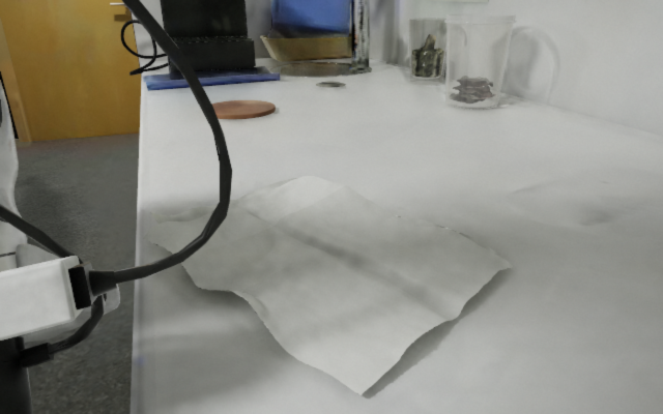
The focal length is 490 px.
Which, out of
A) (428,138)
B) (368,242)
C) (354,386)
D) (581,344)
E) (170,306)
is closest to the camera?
(354,386)

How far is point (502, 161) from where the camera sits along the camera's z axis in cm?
50.4

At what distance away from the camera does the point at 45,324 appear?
6.32 inches

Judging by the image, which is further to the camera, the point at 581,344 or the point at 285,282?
the point at 285,282

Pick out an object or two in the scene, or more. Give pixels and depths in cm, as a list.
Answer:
- blue mat (264, 71): 109.1 cm
- clear plastic tub (472, 60): 70.2 cm
- black boxy appliance (196, 40): 96.3 cm
- white napkins (346, 289): 27.6 cm
- round brown coaster (263, 110): 70.8 cm

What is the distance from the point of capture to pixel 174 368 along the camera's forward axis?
229 millimetres

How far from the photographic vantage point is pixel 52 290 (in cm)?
16.2

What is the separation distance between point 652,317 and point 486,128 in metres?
0.399

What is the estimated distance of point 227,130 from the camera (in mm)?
629

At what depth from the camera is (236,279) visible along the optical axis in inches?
11.39

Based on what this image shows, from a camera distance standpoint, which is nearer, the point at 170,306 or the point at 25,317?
the point at 25,317

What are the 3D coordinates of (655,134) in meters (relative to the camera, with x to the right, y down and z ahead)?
(0.384, -0.087, 0.582)

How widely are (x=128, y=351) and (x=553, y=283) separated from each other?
5.159ft

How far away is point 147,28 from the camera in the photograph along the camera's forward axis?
154 millimetres

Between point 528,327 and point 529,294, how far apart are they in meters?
0.033

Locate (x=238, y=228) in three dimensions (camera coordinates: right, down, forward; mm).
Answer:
(-65, 15, 346)

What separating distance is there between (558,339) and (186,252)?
0.185 m

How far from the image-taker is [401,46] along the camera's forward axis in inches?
44.96
